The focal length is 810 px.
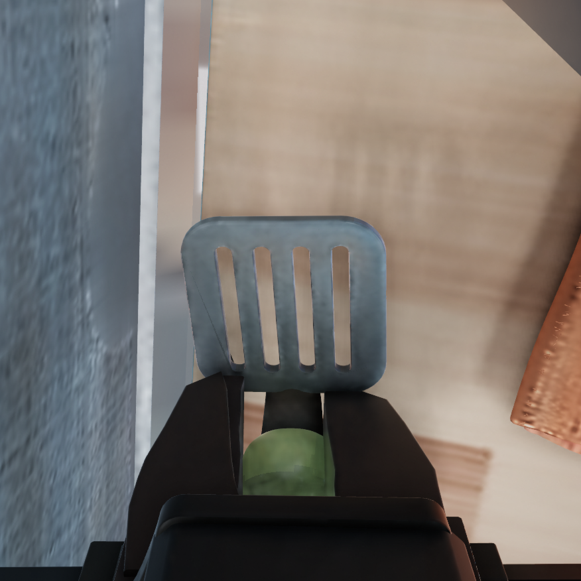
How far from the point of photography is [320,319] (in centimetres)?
13.3

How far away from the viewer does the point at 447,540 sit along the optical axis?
72mm

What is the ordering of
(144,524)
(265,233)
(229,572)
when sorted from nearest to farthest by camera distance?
1. (229,572)
2. (144,524)
3. (265,233)

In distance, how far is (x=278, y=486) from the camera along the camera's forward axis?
0.133 m

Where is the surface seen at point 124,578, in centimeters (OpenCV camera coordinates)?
(-2.0, 3.4, 9.7)

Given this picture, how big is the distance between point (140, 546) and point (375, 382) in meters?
0.055

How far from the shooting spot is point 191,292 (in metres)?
0.132

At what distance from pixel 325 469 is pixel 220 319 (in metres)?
0.030

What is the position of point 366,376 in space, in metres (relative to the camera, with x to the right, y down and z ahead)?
(0.013, 0.015, 0.140)

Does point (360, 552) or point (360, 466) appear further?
point (360, 466)

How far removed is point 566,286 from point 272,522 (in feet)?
0.310

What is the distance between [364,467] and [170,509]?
0.160ft

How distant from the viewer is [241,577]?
0.067 metres

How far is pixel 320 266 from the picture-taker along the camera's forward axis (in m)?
0.127

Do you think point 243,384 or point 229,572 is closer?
point 229,572

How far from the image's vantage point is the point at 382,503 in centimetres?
7.5

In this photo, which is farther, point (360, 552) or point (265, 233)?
point (265, 233)

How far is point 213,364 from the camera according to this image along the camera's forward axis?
14.1cm

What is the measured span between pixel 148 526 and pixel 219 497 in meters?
0.032

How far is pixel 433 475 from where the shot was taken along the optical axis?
4.59 inches

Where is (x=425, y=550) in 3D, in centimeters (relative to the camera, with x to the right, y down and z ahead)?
(1.2, 2.3, 7.1)

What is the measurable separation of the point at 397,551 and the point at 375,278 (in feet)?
0.204

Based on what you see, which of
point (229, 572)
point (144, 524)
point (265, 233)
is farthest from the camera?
point (265, 233)
